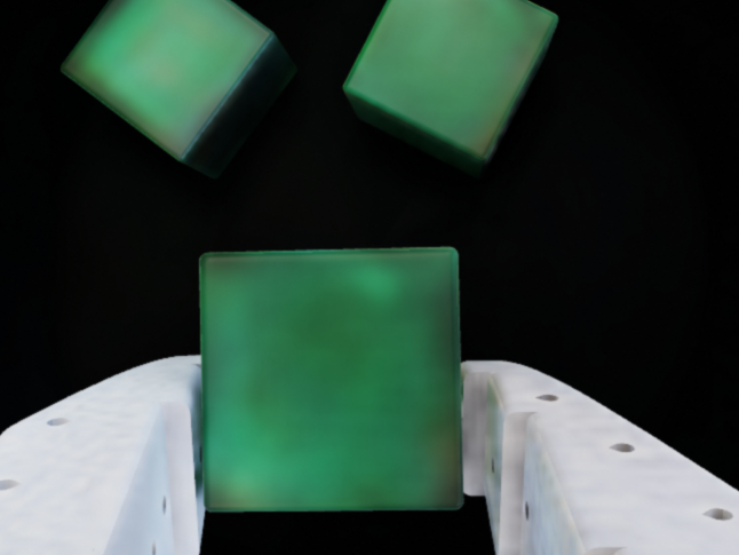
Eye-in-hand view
Prompt: Estimate how far from the lens the green cube at (x=281, y=365) is.
1) 0.079 m 2) 0.026 m 3) 0.045 m
Response: 1

Prompt: Is the gap between the camera and point (x=253, y=80) smaller than 0.3 m?
1) No 2) Yes
Response: 2

Prompt: Looking at this photo, is point (x=302, y=179) or point (x=507, y=106) farther from where the picture was taken?
1) point (x=302, y=179) 2) point (x=507, y=106)
Response: 1

Prompt: distance from camera to point (x=62, y=306)?
1) 0.152 m 2) 0.036 m 3) 0.094 m 4) 0.058 m
Response: 1

Prompt: Which one is more distant from the lens: point (x=453, y=290) or point (x=692, y=5)?
1) point (x=453, y=290) 2) point (x=692, y=5)
Response: 2

Prompt: what's the real distance the green cube at (x=281, y=365) to point (x=62, y=306)
1) 0.056 m 2) 0.082 m
Response: 2

Prompt: I'd like the distance from the camera to point (x=398, y=275).
1) 0.037 m 2) 0.079 m
Response: 2

Prompt: how far apart point (x=302, y=179) and point (x=453, y=290)
1) 0.719 m 2) 0.074 m 3) 0.158 m 4) 0.337 m
Response: 2

